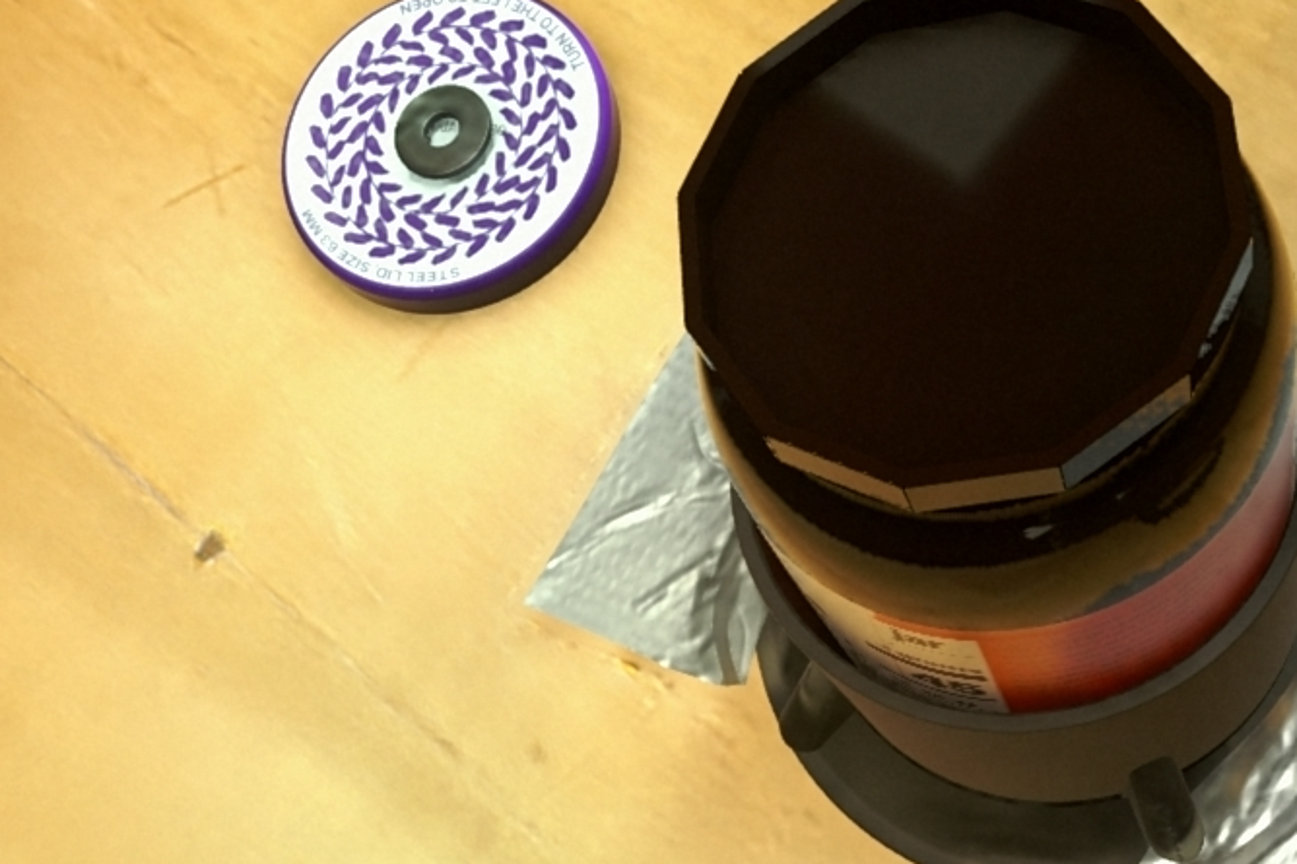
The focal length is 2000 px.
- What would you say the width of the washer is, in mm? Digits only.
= 19
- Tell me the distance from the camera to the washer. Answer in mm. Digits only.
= 371
